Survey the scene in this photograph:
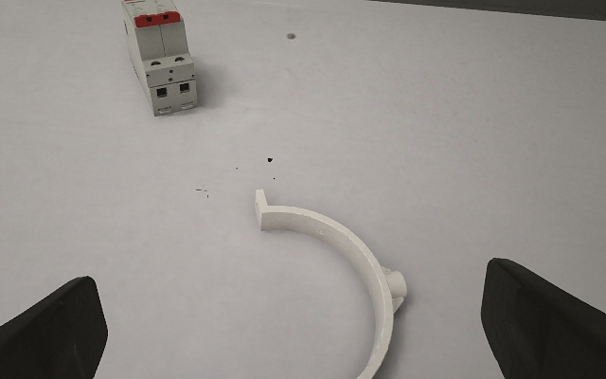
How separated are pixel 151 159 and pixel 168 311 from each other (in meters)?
0.12

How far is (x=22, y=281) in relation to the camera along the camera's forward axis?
9.55 inches

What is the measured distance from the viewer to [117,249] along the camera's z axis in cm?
26.2

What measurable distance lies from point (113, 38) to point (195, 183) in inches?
7.47

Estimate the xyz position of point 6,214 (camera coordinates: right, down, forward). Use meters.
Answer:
(-0.181, 0.015, 0.269)

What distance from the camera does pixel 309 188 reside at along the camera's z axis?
309mm

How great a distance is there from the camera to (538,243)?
0.984ft

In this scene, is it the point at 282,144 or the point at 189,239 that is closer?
the point at 189,239

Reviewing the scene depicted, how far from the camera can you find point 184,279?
10.00 inches

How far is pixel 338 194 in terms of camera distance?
308 mm

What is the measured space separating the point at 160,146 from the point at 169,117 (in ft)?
0.10

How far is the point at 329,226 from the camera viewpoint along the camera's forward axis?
0.27 metres

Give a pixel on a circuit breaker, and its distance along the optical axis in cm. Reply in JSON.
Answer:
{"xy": [145, 22], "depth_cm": 29.6}

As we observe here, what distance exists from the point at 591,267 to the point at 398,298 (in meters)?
0.14

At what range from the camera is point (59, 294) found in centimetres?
10.2

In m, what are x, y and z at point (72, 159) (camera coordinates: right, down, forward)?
(-0.158, -0.020, 0.302)

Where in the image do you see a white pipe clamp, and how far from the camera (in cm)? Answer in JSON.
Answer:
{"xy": [388, 287], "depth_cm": 24.2}

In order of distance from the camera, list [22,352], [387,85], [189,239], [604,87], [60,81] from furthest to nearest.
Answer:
[604,87] → [387,85] → [60,81] → [189,239] → [22,352]

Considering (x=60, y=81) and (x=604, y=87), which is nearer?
(x=60, y=81)
